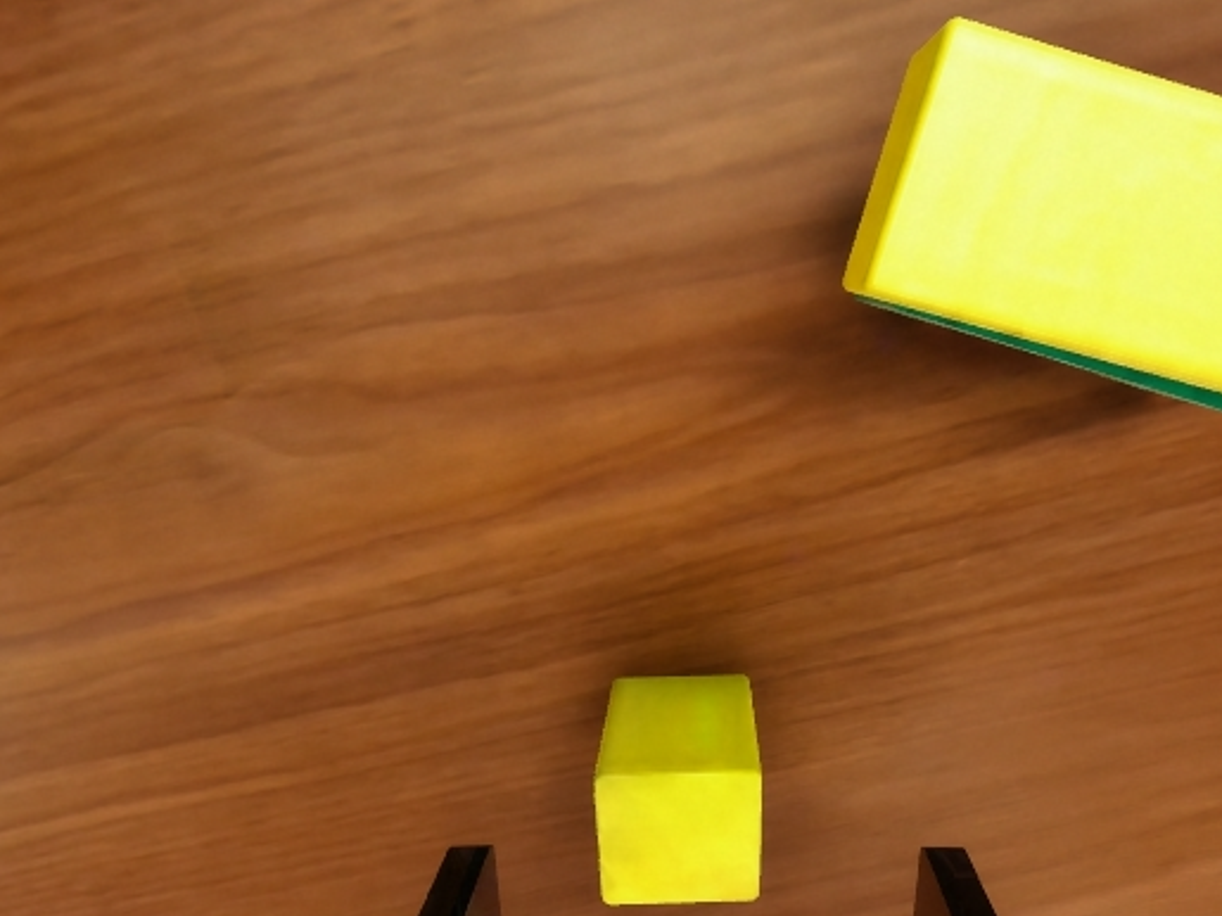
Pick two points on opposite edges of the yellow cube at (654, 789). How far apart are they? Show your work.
Physical span ≈ 2.8 cm
Edges: (595, 791), (761, 787)
Span in pixels = √((761 - 595)² + (791 - 787)²) = 166 px
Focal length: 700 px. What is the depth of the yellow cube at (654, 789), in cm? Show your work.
Depth = focal length · physical span / span in pixels = 700 · 2.8 / 166 = 11.8 cm
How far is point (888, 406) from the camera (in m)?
0.130
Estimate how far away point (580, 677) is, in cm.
14.8
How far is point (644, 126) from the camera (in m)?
0.116
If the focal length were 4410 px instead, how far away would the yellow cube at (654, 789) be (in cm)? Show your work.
Depth = focal length · physical span / span in pixels = 4410 · 2.8 / 166 = 74.4 cm
